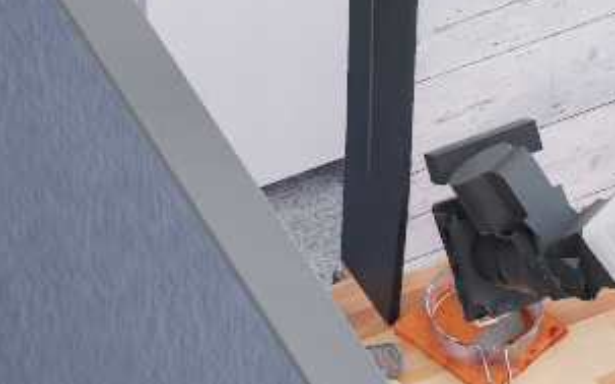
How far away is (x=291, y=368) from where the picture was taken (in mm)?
3983

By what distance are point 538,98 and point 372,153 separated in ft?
0.50

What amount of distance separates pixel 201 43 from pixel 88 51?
0.69m

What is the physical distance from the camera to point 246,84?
16.245 ft

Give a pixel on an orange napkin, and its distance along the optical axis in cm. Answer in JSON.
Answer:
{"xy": [411, 322], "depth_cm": 425.7}

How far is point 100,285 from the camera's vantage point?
4.40 meters

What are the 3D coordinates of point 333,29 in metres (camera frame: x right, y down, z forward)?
(0.025, -0.156, 4.955)

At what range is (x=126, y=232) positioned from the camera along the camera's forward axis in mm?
4275

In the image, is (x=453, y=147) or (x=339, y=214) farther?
(x=339, y=214)

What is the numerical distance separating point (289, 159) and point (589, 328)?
84.5 cm

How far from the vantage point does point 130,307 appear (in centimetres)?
433.9

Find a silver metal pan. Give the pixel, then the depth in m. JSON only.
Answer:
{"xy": [494, 346], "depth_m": 4.202}

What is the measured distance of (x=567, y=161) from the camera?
14.115 feet

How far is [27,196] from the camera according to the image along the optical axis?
4.52m

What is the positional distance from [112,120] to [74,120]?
0.11 metres

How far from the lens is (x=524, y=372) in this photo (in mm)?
4233

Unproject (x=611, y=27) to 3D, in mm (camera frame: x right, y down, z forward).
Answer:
(248, -134, 4205)
